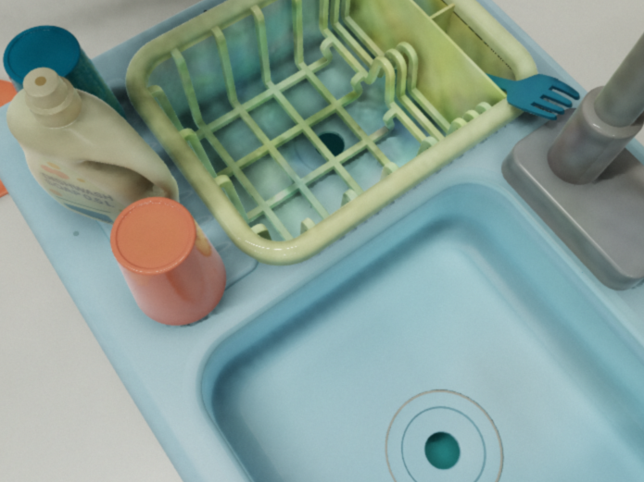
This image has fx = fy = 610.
**Question:** If you measured straight from the yellow green dish basket near (457, 57) to the blue toy fork near (520, 93) with a ruler, what would you get in inches? Number only.
**Answer:** 1.6

**Question:** If you measured straight from the red cup near (160, 278) to point (611, 106) with a ruler, what would you get in inches? Number only.
**Answer:** 7.2

**Question:** If you measured straight from the grey toy faucet near (619, 207) to the soap bottle near (81, 162) with a ruler, what would you get in inches? Number only.
**Answer:** 9.0

**Question:** If you measured straight from point (100, 339) to point (257, 331) with a ruler, what would you get in inches? Number only.
**Answer:** 2.8

**Question:** If you measured straight from point (115, 328) to point (172, 190) with a ruler, what would you get in inches? Number only.
**Answer:** 2.6

**Question:** If you measured straight from point (604, 244) to point (414, 287) with a ruler, what would you get in inches? Number only.
**Answer:** 4.0

